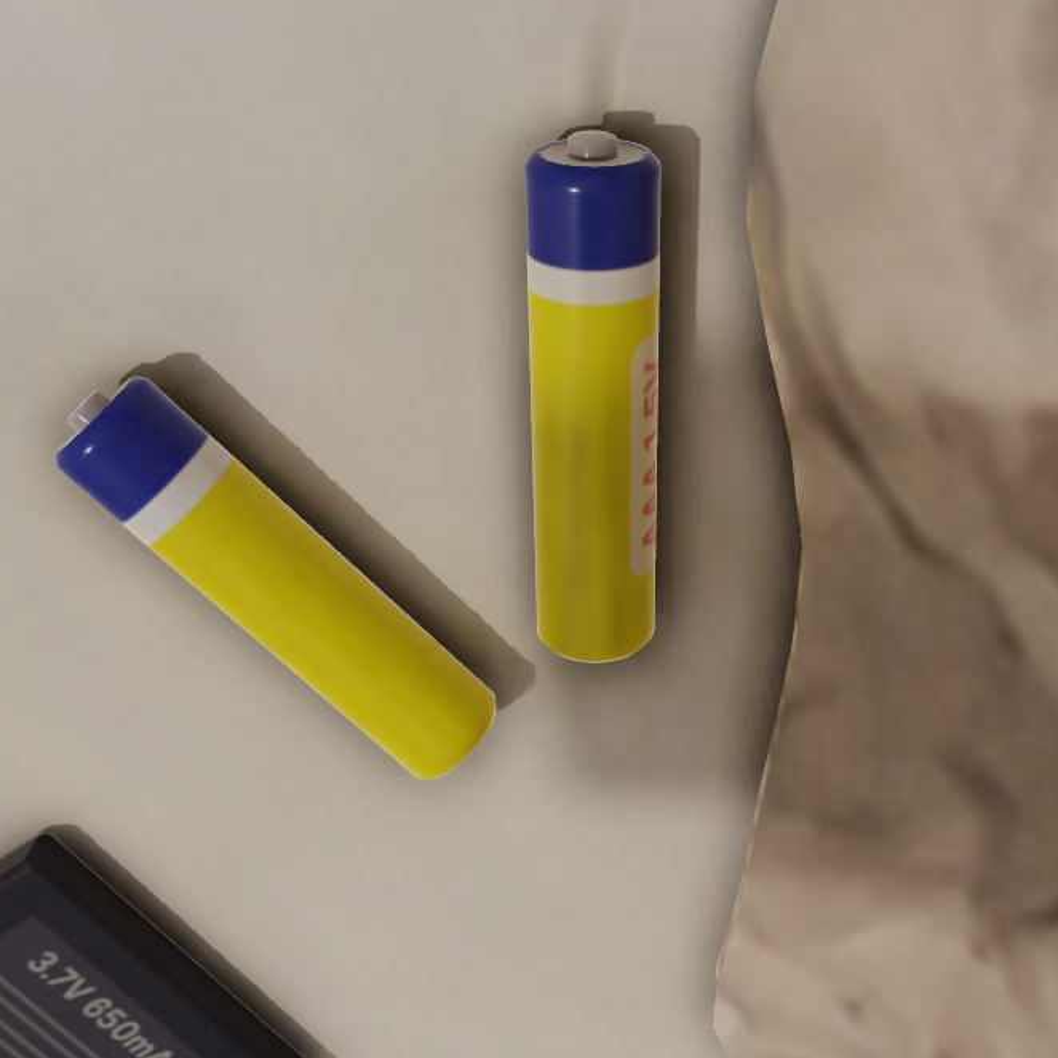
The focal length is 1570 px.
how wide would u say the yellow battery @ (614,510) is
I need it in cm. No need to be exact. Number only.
1

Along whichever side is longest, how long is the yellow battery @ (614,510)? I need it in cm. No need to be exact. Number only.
4

